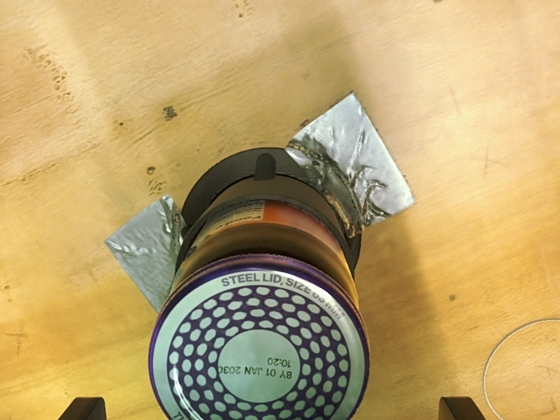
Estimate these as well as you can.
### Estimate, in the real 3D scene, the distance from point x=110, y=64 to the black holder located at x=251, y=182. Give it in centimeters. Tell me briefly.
Estimated: 10.1 centimetres.

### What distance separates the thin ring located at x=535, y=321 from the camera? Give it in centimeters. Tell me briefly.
Estimated at 27.6 centimetres.

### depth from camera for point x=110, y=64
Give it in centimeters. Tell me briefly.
Around 24.2 centimetres.

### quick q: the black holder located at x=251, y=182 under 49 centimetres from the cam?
Yes

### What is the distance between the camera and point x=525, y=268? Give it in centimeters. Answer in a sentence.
That's 27.0 centimetres.

